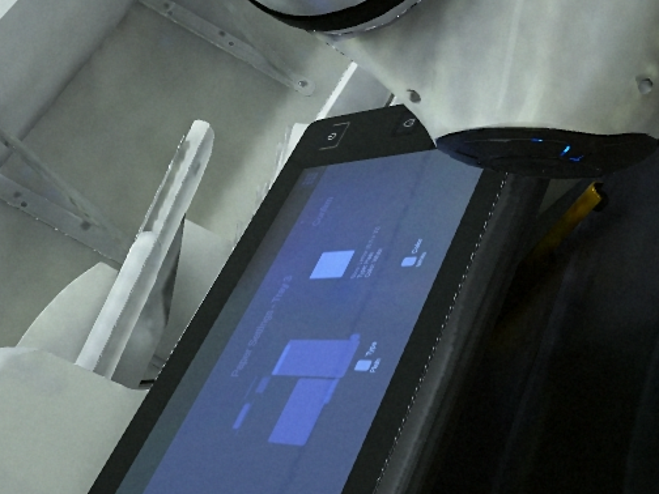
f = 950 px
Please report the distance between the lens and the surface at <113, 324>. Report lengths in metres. 0.58m
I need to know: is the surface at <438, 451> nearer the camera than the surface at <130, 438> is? Yes
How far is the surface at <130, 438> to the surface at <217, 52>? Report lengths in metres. 1.03m
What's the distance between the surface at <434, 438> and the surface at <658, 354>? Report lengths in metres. 0.19m
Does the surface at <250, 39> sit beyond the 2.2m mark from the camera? No
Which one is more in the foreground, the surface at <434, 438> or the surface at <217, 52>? The surface at <434, 438>
